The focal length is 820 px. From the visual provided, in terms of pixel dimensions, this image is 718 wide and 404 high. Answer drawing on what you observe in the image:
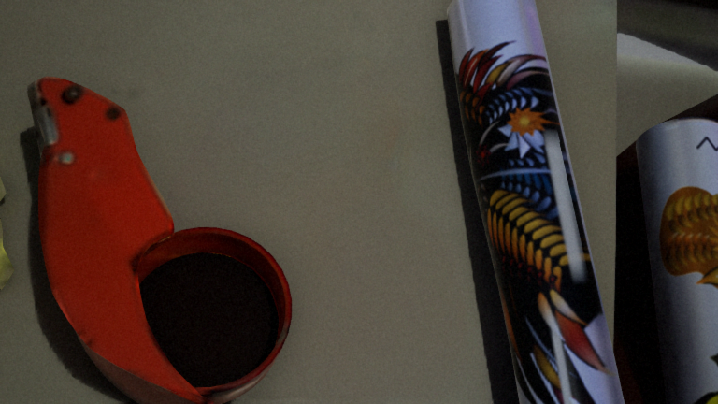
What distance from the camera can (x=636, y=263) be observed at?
49.2 centimetres

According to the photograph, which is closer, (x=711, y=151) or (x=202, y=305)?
(x=202, y=305)

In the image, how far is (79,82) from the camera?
436mm

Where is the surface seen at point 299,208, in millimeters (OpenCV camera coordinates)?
(-31, 3, 430)

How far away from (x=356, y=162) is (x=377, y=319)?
88mm

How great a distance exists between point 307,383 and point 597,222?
186 millimetres

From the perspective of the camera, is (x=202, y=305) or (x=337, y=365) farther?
(x=337, y=365)

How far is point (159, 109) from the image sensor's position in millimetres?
438

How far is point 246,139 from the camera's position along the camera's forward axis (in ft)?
1.443

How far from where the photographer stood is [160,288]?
0.376 meters

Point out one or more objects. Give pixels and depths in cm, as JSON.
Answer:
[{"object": "orange tape dispenser", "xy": [100, 216], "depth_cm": 35.4}, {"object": "white printed roll", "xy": [537, 185], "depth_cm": 40.3}]

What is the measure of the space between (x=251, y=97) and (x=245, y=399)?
0.164 m

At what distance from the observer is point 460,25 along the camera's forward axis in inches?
18.02

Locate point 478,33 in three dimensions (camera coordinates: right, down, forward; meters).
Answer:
(0.065, -0.092, 0.444)

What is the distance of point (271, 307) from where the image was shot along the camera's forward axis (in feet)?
1.251

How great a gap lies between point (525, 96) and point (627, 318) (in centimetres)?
15.1

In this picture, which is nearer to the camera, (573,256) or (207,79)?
(573,256)

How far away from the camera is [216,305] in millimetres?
377
